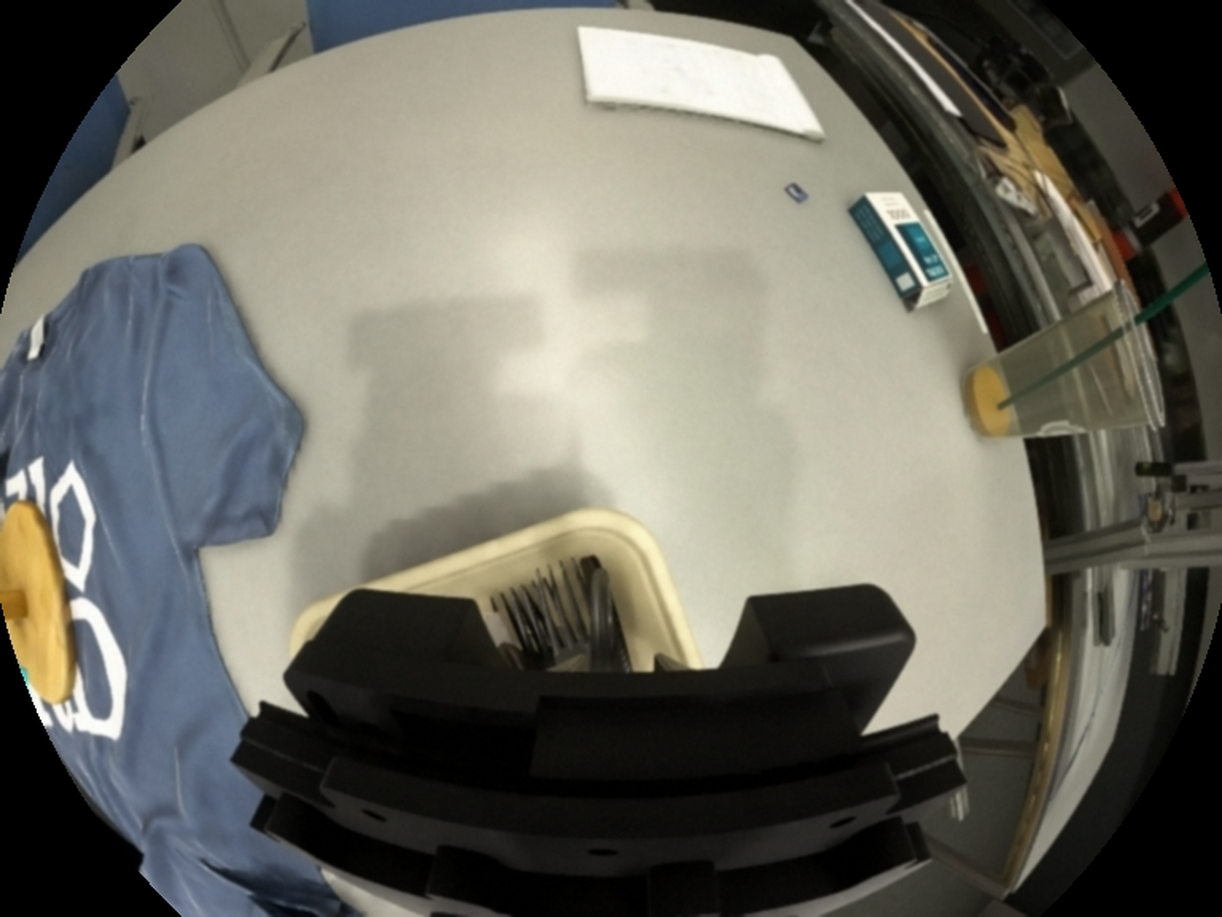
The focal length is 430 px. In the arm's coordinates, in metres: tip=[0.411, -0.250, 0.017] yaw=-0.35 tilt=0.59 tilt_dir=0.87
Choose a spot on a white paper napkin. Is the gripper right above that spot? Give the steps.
White paper napkin: pixel (672, 74)
Where the gripper would land: (615, 654)
Gap right in the image ≈ 0.062 m
Gap up in the image ≈ 0.403 m
Image right, in the arm's axes = (cos(yaw), sin(yaw)) = (cos(-0.35), sin(-0.35)) = (0.939, -0.343)
Image up, in the arm's axes = (-sin(yaw), cos(yaw)) = (0.343, 0.939)
Move = gap right × image right + gap up × image up = 0.062 × (0.939, -0.343) + 0.403 × (0.343, 0.939) = (0.196, 0.357) m
New position = tip + move = (0.411, -0.250) + (0.196, 0.357) = (0.607, 0.107) m
Length of the move = √(0.196² + 0.357²) = 0.407 m
Lined up (within 0.02 m)? 0.407 ≥ 0.02, so no
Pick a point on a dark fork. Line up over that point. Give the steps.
Dark fork: pixel (575, 651)
Where the gripper would land: (615, 654)
Gap right in the image ≈ -0.014 m
Gap up in the image ≈ -0.003 m
Image right, in the arm's axes = (cos(yaw), sin(yaw)) = (cos(-0.35), sin(-0.35)) = (0.939, -0.343)
Image up, in the arm's axes = (-sin(yaw), cos(yaw)) = (0.343, 0.939)
Move = gap right × image right + gap up × image up = -0.014 × (0.939, -0.343) + (-0.003) × (0.343, 0.939) = (-0.014, 0.002) m
New position = tip + move = (0.411, -0.250) + (-0.014, 0.002) = (0.397, -0.248) m
Length of the move = √((-0.014)² + 0.002²) = 0.014 m
Lined up to begin with (within 0.02 m)? 0.014 < 0.02, so yes
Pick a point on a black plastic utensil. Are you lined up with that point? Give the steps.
Black plastic utensil: pixel (605, 607)
Where the gripper would land: (615, 654)
Gap right in the image ≈ -0.004 m
Gap up in the image ≈ 0.020 m
Image right, in the arm's axes = (cos(yaw), sin(yaw)) = (cos(-0.35), sin(-0.35)) = (0.939, -0.343)
Image up, in the arm's axes = (-sin(yaw), cos(yaw)) = (0.343, 0.939)
Move = gap right × image right + gap up × image up = -0.004 × (0.939, -0.343) + 0.020 × (0.343, 0.939) = (0.003, 0.020) m
New position = tip + move = (0.411, -0.250) + (0.003, 0.020) = (0.414, -0.230) m
Length of the move = √(0.003² + 0.020²) = 0.02022 m
Lined up (within 0.02 m)? 0.02022 ≥ 0.02, so no
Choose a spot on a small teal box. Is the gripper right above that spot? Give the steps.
Small teal box: pixel (912, 276)
Where the gripper would land: (615, 654)
Gap right in the image ≈ 0.236 m
Gap up in the image ≈ 0.221 m
Image right, in the arm's axes = (cos(yaw), sin(yaw)) = (cos(-0.35), sin(-0.35)) = (0.939, -0.343)
Image up, in the arm's axes = (-sin(yaw), cos(yaw)) = (0.343, 0.939)
Move = gap right × image right + gap up × image up = 0.236 × (0.939, -0.343) + 0.221 × (0.343, 0.939) = (0.297, 0.127) m
New position = tip + move = (0.411, -0.250) + (0.297, 0.127) = (0.708, -0.123) m
Length of the move = √(0.297² + 0.127²) = 0.323 m
Lined up (within 0.02 m)? 0.323 ≥ 0.02, so no
